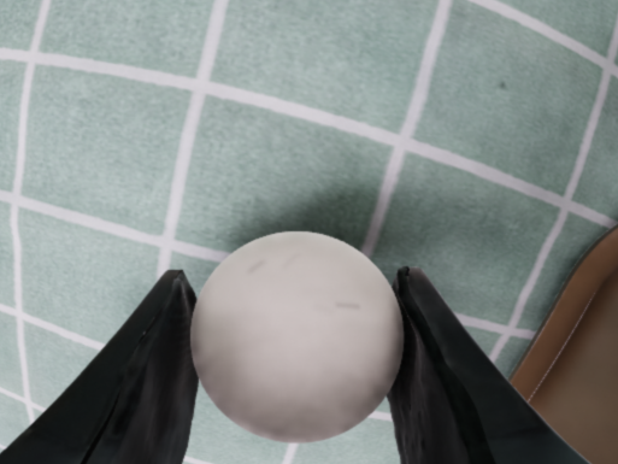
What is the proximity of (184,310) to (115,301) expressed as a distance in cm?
4.7

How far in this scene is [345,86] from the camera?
0.09 m

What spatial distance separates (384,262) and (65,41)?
0.321 feet

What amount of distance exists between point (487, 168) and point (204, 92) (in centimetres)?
6.9

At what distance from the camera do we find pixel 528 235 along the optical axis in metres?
0.10

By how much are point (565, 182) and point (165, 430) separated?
0.352 feet

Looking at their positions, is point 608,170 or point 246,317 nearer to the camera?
point 246,317

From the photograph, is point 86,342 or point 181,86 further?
point 86,342

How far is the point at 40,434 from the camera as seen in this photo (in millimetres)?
43

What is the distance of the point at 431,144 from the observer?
0.10 meters

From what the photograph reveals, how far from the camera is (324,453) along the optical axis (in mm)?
127

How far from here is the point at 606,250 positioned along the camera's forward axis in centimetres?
9.9

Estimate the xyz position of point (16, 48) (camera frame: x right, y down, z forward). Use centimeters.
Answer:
(-7.7, -4.9, 8.7)

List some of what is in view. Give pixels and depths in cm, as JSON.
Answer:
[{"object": "white table tennis ball", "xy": [277, 339], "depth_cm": 6.0}]

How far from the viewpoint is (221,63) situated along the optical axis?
0.297ft

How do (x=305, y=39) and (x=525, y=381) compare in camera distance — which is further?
(x=525, y=381)

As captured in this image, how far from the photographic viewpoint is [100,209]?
10.1 centimetres

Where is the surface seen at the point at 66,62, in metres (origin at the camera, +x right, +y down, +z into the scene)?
(-0.060, -0.043, 0.089)
